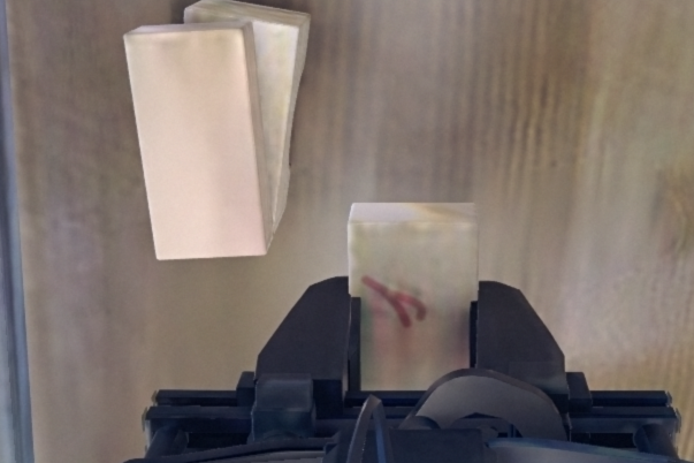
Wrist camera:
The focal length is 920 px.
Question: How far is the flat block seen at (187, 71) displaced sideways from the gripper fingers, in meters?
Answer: 0.055 to the left

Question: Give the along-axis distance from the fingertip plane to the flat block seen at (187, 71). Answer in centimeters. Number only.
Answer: 2.6

